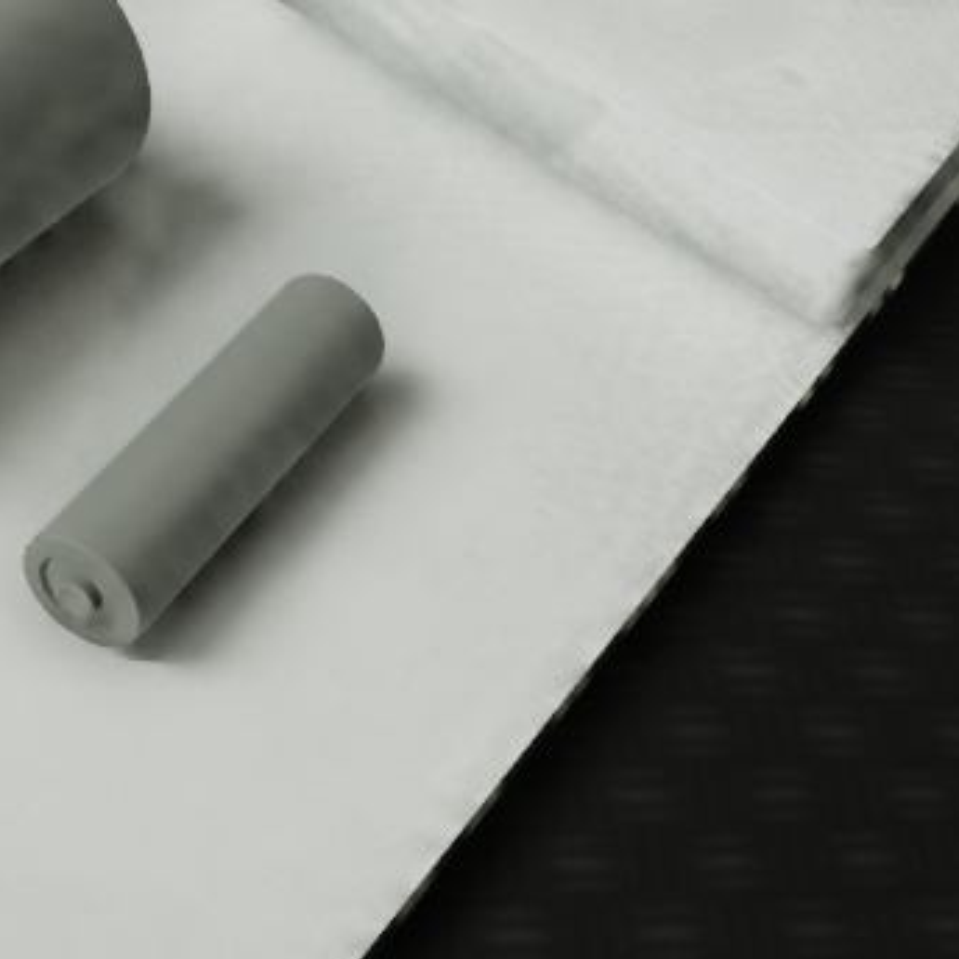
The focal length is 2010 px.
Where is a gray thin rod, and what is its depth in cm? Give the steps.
Position in the image: (104, 553)
Opposite edges: (158, 412), (257, 504)
Size in the image = √((257 - 158)² + (504 - 412)²) = 135 px
Actual size ≈ 1.4 cm
Depth = focal length × actual size / size in the image = 2010 × 1.4 / 135 = 20.8 cm
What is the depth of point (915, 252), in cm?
27.9
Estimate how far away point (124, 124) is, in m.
0.22
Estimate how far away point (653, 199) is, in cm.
26.4
